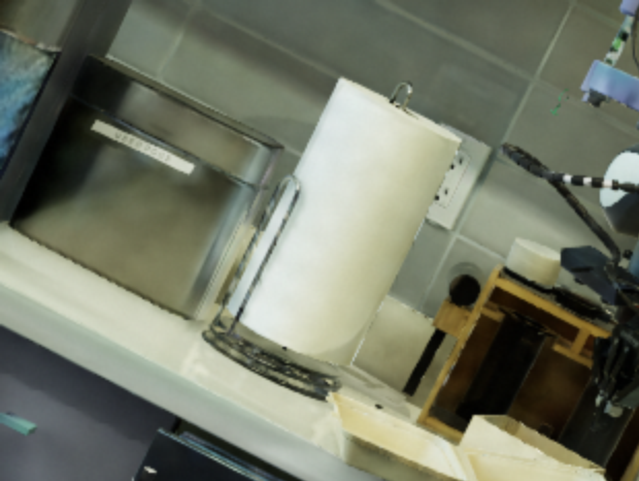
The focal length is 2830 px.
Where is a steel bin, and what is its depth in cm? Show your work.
Location: (132, 182)
Edge pixels: (37, 163), (235, 257)
Span in the image = sqrt((235 - 37)^2 + (257 - 163)^2) = 219 px
Real span ≈ 24.3 cm
Depth = focal length * real span / span in the image = 2830 * 24.3 / 219 = 314.0 cm
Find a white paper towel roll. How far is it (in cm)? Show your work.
Location: (351, 257)
Edge pixels: (296, 202), (405, 257)
Span in the image = sqrt((405 - 296)^2 + (257 - 202)^2) = 122 px
Real span ≈ 13.4 cm
Depth = focal length * real span / span in the image = 2830 * 13.4 / 122 = 310.8 cm
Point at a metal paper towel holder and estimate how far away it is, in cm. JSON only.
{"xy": [287, 356], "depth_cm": 308.3}
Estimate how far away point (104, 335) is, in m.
2.820
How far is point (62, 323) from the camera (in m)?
2.820
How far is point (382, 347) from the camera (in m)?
3.394
